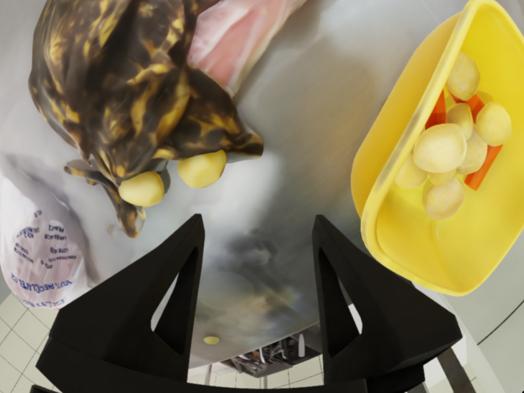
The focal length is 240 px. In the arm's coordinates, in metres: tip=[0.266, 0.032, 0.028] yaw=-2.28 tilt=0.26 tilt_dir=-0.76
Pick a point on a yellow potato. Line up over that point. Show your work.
Yellow potato: at (444, 198)
Going straight down, the gripper lands at: (257, 161)
Gap right in the image ≈ 0.184 m
Gap up in the image ≈ -0.023 m
Image right, in the arm's axes = (cos(yaw), sin(yaw)) = (cos(-2.28), sin(-2.28)) = (-0.651, -0.759)
Image up, in the arm's axes = (-sin(yaw), cos(yaw)) = (0.759, -0.651)
Move = gap right × image right + gap up × image up = 0.184 × (-0.651, -0.759) + (-0.023) × (0.759, -0.651) = (-0.137, -0.125) m
New position = tip + move = (0.266, 0.032) + (-0.137, -0.125) = (0.129, -0.093) m
Length of the move = √((-0.137)² + (-0.125)²) = 0.185 m
Already lined up (within 0.02 m)? 0.185 ≥ 0.02, so no
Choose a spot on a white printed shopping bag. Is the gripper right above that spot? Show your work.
White printed shopping bag: at (53, 258)
Going straight down, the gripper lands at: (257, 161)
Gap right in the image ≈ -0.216 m
Gap up in the image ≈ -0.084 m
Image right, in the arm's axes = (cos(yaw), sin(yaw)) = (cos(-2.28), sin(-2.28)) = (-0.651, -0.759)
Image up, in the arm's axes = (-sin(yaw), cos(yaw)) = (0.759, -0.651)
Move = gap right × image right + gap up × image up = -0.216 × (-0.651, -0.759) + (-0.084) × (0.759, -0.651) = (0.077, 0.219) m
New position = tip + move = (0.266, 0.032) + (0.077, 0.219) = (0.343, 0.251) m
Length of the move = √(0.077² + 0.219²) = 0.232 m
Lined up (within 0.02 m)? 0.232 ≥ 0.02, so no
